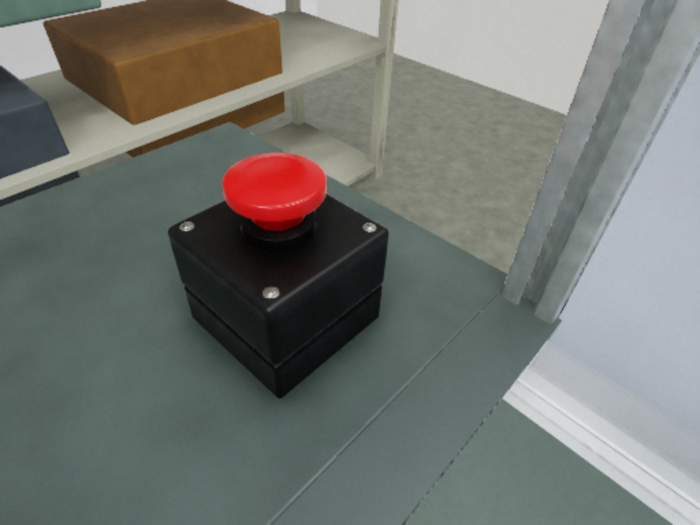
From the image, the width of the stop button at 278,282 is estimated at nine centimetres.
